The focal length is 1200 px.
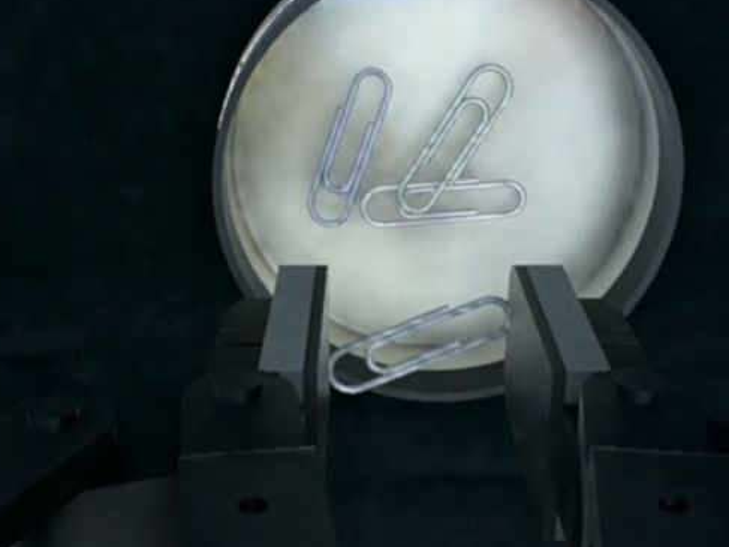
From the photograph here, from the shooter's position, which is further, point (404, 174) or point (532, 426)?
point (404, 174)

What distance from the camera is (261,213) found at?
0.21 meters

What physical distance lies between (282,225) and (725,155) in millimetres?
77

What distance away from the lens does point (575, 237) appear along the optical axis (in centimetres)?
21.0

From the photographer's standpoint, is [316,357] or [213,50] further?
[213,50]

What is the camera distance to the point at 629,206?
0.683 feet

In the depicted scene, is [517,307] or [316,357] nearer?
[316,357]

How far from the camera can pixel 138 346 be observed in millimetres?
216

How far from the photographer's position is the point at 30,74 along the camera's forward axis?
19.8cm

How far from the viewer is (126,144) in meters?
0.20

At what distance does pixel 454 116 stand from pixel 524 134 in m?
0.01

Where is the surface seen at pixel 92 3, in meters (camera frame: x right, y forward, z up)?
(-0.044, 0.194, 0.043)

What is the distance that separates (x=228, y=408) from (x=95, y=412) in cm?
1.3

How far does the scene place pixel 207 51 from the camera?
0.649 ft

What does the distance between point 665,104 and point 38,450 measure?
11.1 centimetres

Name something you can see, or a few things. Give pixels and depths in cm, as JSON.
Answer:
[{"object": "silver paperclip", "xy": [413, 363], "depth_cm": 17.2}]

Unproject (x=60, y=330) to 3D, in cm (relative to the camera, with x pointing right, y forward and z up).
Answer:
(-5.4, 21.5, -1.0)

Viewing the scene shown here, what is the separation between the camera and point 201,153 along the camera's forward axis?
0.20 m
